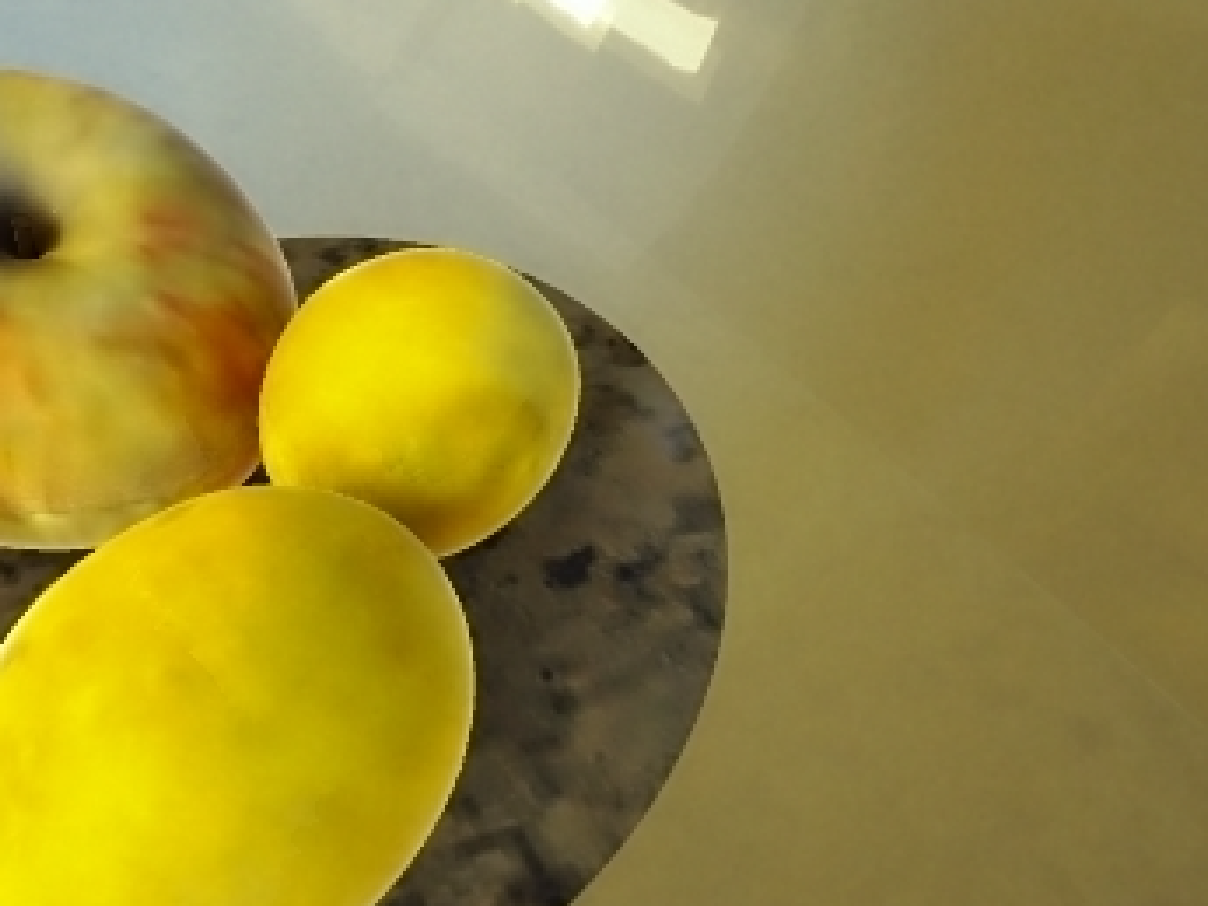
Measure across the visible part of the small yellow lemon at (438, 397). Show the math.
Actual size: about 5.0 cm
Endpoints: (287, 328), (563, 454)
Apparent size = sqrt((563 - 287)^2 + (454 - 328)^2) = 303 px
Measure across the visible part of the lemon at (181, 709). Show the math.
Actual size: about 4.8 cm
Endpoints: (56, 584), (374, 902)
Apparent size = sqrt((374 - 56)^2 + (902 - 584)^2) = 450 px
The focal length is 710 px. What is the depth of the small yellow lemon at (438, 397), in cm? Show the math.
Distance from the camera = focal length * actual size / apparent size = 710 * 5.0 / 303 = 11.7 cm
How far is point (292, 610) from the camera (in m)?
0.074
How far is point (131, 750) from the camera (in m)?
0.063
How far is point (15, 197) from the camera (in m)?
0.111
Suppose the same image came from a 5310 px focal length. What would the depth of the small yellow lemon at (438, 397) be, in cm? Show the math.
Distance from the camera = focal length * actual size / apparent size = 5310 * 5.0 / 303 = 87.6 cm
